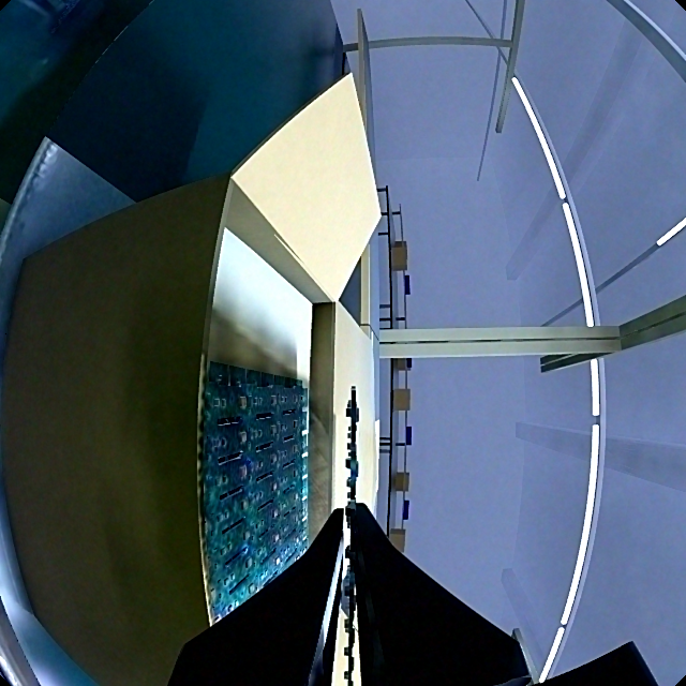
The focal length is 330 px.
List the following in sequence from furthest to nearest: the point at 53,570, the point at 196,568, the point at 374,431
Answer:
1. the point at 374,431
2. the point at 53,570
3. the point at 196,568

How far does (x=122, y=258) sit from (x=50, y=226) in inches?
6.49

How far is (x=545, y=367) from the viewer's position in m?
1.600

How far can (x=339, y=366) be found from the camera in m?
0.278

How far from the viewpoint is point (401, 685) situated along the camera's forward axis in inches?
0.93

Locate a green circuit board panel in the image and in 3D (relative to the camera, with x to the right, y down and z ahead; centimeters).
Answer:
(351,594), at (0.2, 7.6, 7.9)

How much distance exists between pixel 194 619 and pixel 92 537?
58mm

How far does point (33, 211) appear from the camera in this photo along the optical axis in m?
0.156

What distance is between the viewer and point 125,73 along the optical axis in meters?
0.207

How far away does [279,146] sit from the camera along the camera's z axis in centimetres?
11.5

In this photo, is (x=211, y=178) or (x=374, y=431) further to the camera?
(x=374, y=431)

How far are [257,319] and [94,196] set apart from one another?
0.216m

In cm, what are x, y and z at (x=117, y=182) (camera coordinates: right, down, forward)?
(-21.8, -15.5, 23.9)

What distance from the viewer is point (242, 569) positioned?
0.425 ft

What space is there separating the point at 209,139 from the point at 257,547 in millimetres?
481

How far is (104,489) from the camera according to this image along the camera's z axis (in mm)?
93

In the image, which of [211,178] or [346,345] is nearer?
[211,178]

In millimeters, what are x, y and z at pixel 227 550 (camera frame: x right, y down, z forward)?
(-51, 93, 121)
